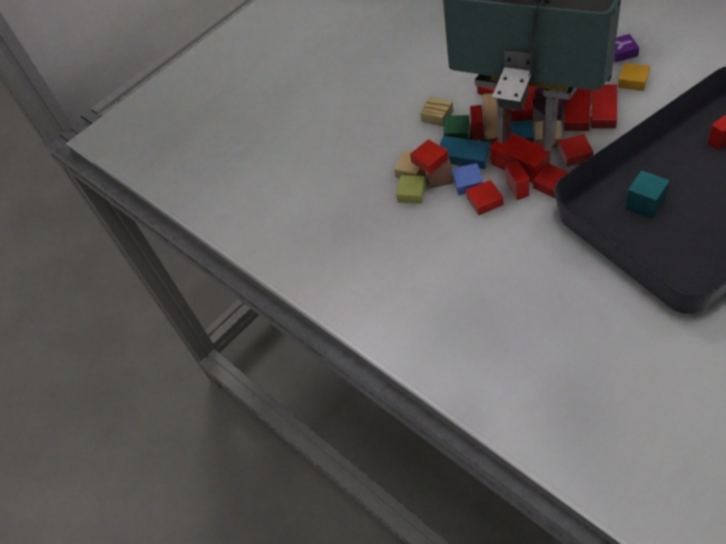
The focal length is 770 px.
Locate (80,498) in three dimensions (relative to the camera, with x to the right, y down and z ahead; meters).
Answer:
(-0.562, 0.451, 1.526)

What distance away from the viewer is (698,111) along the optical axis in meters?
0.845

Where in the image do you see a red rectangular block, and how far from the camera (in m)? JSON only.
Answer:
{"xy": [605, 113], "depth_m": 0.853}

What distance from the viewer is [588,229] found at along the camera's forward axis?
742 mm

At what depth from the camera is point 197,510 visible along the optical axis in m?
1.467

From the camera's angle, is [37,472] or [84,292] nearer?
[37,472]

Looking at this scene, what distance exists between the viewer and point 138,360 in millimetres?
1701

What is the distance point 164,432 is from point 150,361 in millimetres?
184

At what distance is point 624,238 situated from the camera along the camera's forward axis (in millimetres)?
764

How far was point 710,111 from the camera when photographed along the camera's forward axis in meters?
0.844

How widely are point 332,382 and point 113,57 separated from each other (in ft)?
2.550

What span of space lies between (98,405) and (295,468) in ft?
1.567

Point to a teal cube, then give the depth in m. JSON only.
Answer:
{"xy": [654, 192], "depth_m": 0.754}

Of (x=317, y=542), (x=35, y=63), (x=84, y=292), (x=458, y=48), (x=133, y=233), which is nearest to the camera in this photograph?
(x=458, y=48)

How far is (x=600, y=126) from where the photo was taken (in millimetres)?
857

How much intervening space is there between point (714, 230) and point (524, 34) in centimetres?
27.2

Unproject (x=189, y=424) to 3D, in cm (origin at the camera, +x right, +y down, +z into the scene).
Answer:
(-35.8, 31.5, 158.2)

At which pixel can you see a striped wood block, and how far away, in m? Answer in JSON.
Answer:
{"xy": [430, 109], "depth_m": 0.905}

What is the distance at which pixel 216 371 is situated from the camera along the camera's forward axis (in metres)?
1.503

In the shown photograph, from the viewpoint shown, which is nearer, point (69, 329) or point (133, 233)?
point (133, 233)
